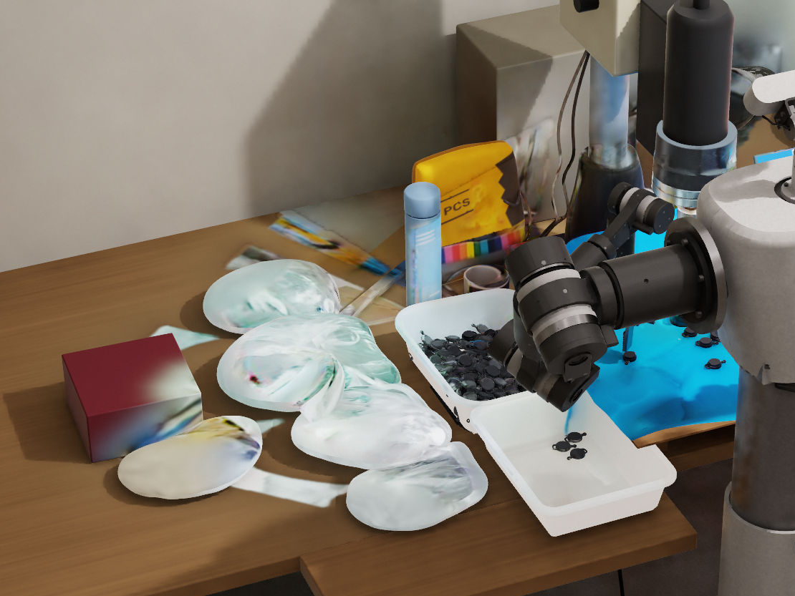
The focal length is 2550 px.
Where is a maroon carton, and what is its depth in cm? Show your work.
Location: (142, 401)
Opposite edges: (70, 409), (196, 384)
Size in the image = sqrt((196 - 70)^2 + (409 - 384)^2) = 128 px
True size ≈ 23.4 cm
Depth = focal length * true size / size in the image = 2550 * 23.4 / 128 = 466.2 cm
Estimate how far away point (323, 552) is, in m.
4.136
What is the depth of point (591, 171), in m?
4.642
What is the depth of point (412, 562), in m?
4.111
